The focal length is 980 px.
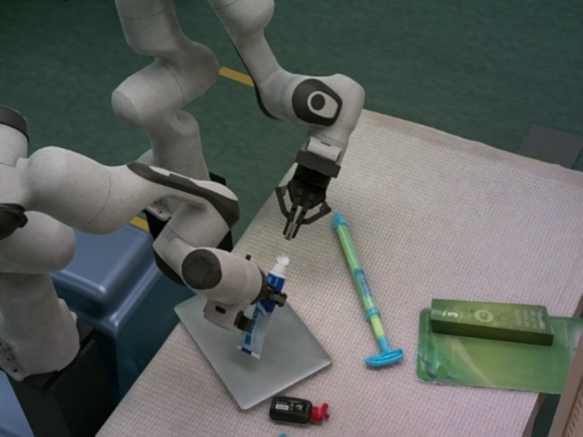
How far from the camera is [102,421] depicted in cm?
222.5

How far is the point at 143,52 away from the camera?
1.962m

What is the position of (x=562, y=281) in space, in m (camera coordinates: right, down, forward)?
(0.587, 0.136, 2.120)

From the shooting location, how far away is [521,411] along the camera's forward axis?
6.264 ft

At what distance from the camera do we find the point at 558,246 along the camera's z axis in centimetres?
218.5

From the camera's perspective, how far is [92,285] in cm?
212.3

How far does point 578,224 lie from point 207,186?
96.0 cm

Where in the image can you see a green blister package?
[446, 352]

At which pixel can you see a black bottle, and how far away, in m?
[288, 406], 1.904 m

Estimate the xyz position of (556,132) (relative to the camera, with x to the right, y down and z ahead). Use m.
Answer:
(0.938, -0.304, 3.462)

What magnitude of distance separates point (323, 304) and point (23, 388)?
660 millimetres

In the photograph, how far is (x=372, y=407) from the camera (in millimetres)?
1927

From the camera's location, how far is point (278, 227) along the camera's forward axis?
225.4 centimetres

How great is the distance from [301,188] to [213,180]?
394 mm

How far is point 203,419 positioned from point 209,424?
0.061 feet

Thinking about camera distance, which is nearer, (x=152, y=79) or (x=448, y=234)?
(x=152, y=79)

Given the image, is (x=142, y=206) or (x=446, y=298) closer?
(x=142, y=206)

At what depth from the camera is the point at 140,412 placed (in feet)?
6.363

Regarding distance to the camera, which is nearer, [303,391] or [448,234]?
[303,391]
